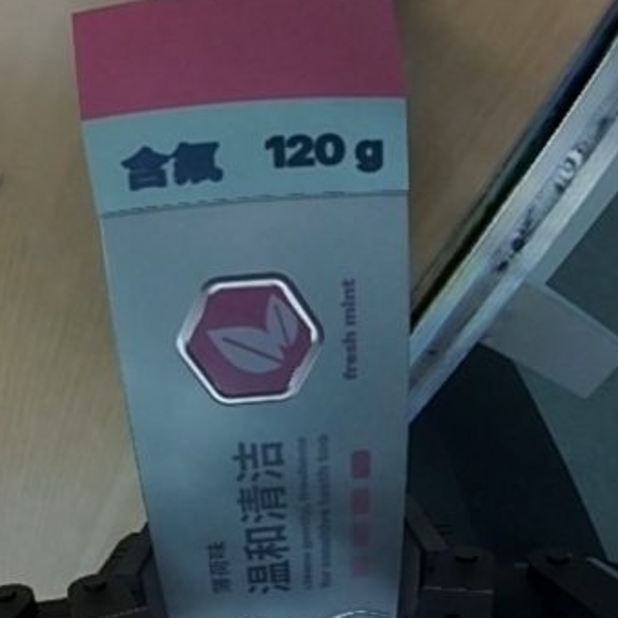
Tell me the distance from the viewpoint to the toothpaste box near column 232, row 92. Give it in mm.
93
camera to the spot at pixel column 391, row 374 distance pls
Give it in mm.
110
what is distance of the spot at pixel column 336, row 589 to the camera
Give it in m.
0.120
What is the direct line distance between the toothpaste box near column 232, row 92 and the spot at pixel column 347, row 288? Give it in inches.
1.6
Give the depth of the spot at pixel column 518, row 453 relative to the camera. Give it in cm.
37.5
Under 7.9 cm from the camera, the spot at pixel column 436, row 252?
No
